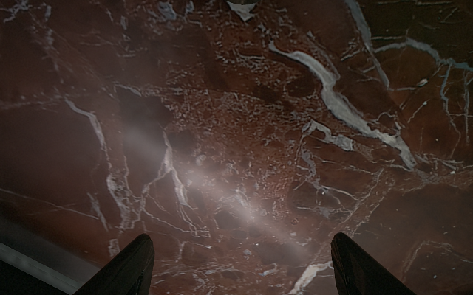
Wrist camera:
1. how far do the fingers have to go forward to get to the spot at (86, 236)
0.049 metres
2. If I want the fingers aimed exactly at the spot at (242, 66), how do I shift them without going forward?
Right 0.001 metres; up 0.064 metres
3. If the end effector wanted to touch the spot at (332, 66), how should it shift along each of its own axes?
Right 0.056 metres; up 0.064 metres; forward 0.077 metres
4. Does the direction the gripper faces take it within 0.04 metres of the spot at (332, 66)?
No
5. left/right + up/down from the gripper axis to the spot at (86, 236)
Left 0.115 metres; down 0.054 metres
